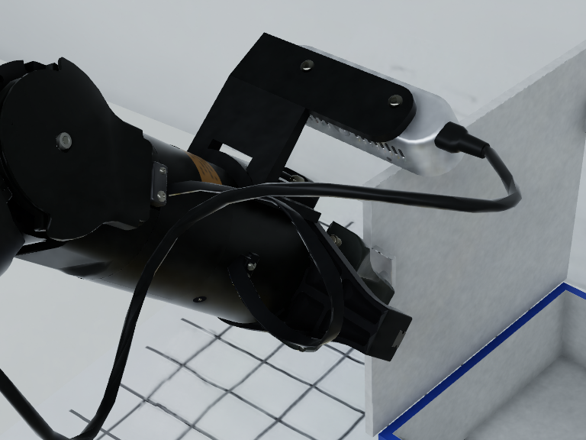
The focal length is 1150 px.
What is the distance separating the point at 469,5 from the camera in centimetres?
86.0

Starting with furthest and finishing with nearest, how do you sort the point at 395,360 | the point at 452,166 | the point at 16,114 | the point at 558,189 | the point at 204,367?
the point at 204,367
the point at 558,189
the point at 395,360
the point at 452,166
the point at 16,114

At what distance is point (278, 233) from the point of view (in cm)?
45.5

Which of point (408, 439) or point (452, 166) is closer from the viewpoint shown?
point (452, 166)

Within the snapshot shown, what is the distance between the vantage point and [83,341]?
91.0 cm

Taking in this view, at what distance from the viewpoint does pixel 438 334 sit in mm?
651

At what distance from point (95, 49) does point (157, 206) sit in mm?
856

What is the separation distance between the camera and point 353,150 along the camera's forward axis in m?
1.030

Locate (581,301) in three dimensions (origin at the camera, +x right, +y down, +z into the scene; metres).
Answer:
(0.183, 0.051, 0.730)

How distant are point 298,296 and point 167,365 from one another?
42.5cm

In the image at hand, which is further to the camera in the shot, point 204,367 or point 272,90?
point 204,367

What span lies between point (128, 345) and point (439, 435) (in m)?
0.343

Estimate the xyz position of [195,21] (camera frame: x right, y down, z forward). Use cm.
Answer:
(-9.2, -18.6, 108.4)

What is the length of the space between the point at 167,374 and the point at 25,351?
0.404 ft

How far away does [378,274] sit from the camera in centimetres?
52.6

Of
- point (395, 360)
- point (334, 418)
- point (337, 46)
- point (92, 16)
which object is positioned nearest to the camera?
point (395, 360)

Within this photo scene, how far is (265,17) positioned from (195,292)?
2.021 ft

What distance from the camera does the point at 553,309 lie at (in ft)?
2.409

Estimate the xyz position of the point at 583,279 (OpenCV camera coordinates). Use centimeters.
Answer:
(23.3, 4.7, 92.5)

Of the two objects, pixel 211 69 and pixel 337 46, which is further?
pixel 211 69

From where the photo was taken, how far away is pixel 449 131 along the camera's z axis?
41.4 centimetres

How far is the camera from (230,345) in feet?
2.921

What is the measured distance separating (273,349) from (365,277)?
0.382 m
